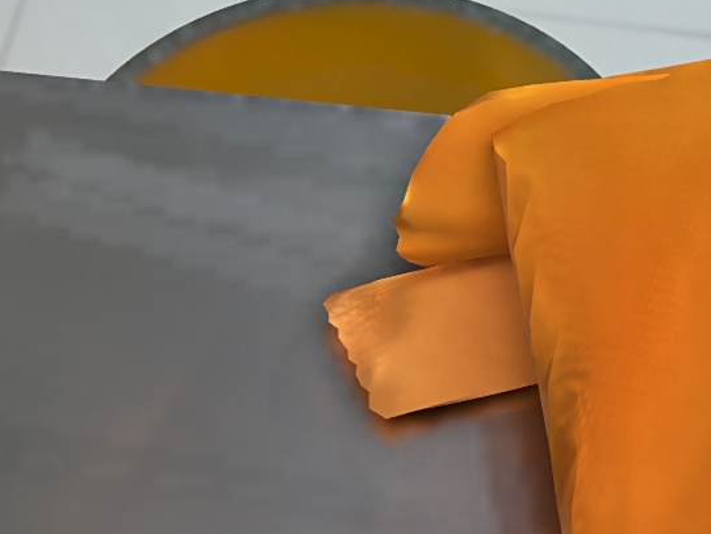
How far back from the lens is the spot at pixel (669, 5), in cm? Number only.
219.1

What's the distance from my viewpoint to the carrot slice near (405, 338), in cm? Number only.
39.5

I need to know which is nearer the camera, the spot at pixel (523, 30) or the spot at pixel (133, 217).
spot at pixel (133, 217)

